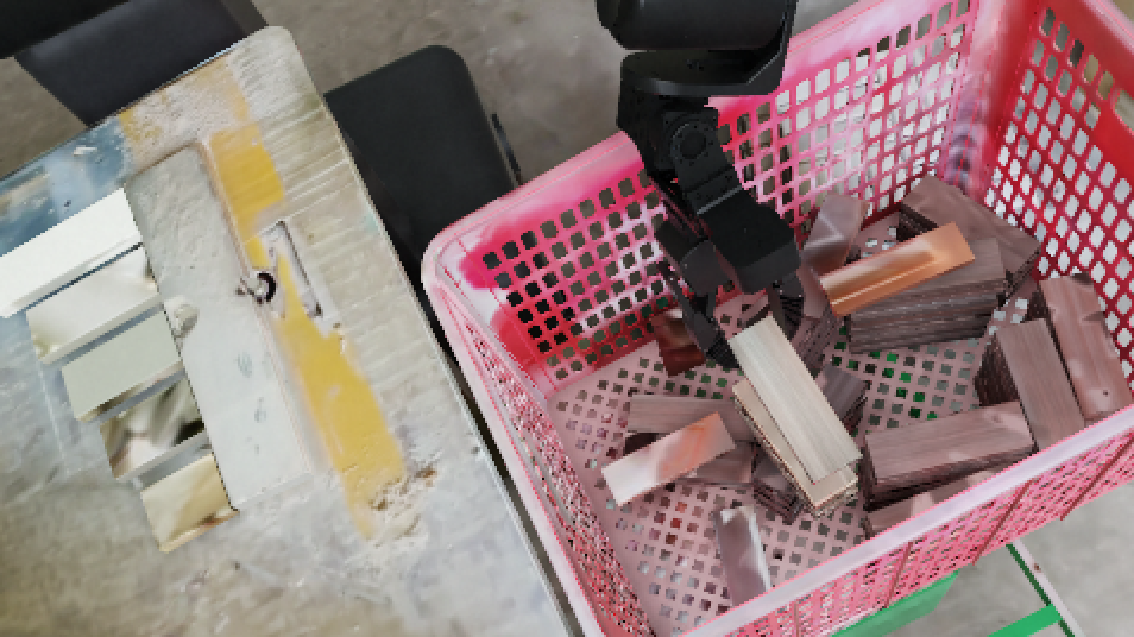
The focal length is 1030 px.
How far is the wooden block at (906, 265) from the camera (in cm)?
101.6
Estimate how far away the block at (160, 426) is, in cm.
75.7
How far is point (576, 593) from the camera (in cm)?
77.4
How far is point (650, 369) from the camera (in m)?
1.245
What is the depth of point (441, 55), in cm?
150.2
